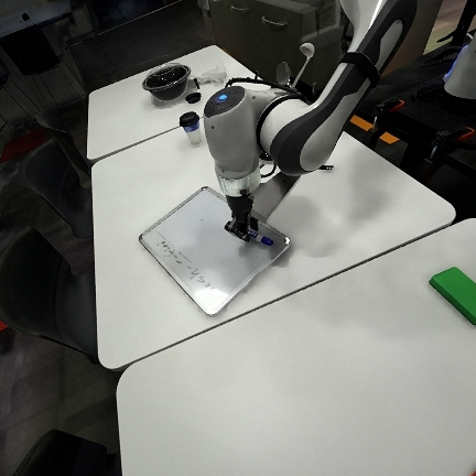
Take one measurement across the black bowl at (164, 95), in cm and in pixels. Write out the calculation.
True size ~ 17.8 cm
Opposite edges: (154, 97), (187, 86)
Size in pixels = sqrt((187 - 154)**2 + (97 - 86)**2) = 35 px
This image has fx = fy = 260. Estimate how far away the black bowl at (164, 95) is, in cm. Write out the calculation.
Distance = focal length * true size / size in pixels = 260 * 17.8 / 35 = 132.2 cm
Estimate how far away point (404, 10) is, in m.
0.327
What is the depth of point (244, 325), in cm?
56.7
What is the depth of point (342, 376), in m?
0.472
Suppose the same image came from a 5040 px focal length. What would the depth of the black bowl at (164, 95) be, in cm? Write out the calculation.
Distance = focal length * true size / size in pixels = 5040 * 17.8 / 35 = 2563.2 cm
